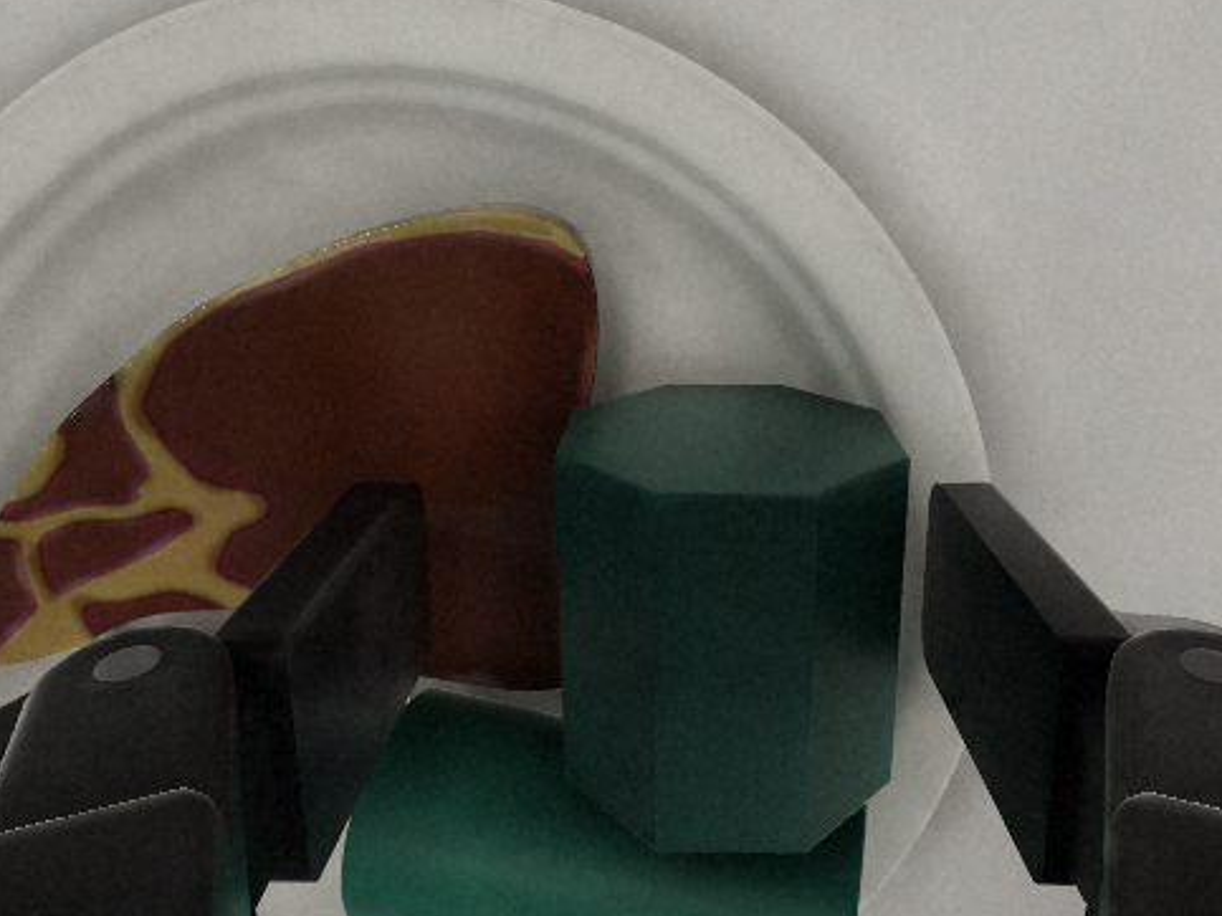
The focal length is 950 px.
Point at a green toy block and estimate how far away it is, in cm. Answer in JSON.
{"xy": [719, 550], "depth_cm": 9.2}
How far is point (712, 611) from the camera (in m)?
0.09
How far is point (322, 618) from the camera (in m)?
0.08
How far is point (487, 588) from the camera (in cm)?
12.4
